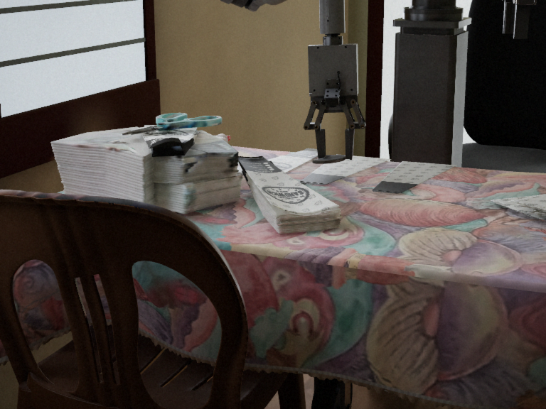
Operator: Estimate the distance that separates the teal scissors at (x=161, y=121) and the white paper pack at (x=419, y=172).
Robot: 51 centimeters
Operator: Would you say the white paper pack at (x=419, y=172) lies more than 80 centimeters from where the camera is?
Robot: yes
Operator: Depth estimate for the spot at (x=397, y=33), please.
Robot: 214 centimeters
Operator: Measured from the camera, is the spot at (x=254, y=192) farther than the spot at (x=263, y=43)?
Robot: no
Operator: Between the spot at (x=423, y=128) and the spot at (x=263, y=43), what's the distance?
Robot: 137 centimeters
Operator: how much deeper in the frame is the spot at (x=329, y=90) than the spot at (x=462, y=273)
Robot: 47 centimeters
